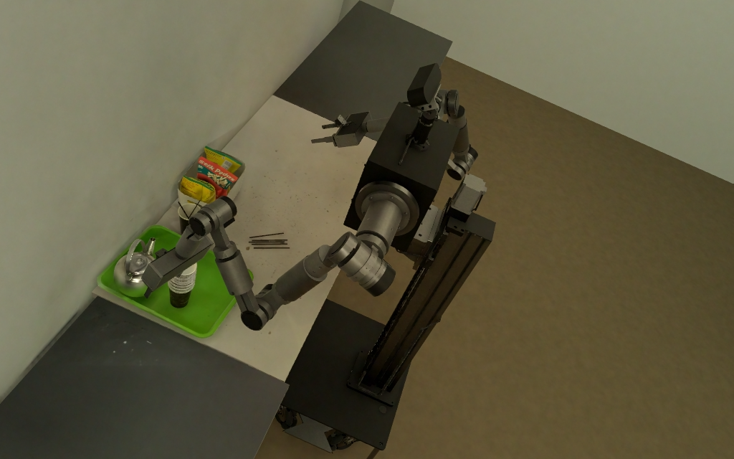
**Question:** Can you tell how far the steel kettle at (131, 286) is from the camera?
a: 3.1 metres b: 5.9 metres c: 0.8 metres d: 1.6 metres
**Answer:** d: 1.6 metres

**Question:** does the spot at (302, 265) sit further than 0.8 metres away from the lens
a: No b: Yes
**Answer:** b: Yes

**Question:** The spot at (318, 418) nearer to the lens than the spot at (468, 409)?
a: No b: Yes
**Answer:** b: Yes

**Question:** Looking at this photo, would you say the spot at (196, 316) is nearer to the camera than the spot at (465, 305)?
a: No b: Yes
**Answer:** b: Yes

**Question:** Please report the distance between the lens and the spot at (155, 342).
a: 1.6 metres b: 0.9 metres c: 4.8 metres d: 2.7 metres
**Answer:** a: 1.6 metres

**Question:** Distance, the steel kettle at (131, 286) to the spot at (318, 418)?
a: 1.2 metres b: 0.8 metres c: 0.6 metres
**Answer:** b: 0.8 metres

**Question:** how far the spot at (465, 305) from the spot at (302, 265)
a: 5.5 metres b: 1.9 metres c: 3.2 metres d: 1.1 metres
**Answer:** b: 1.9 metres

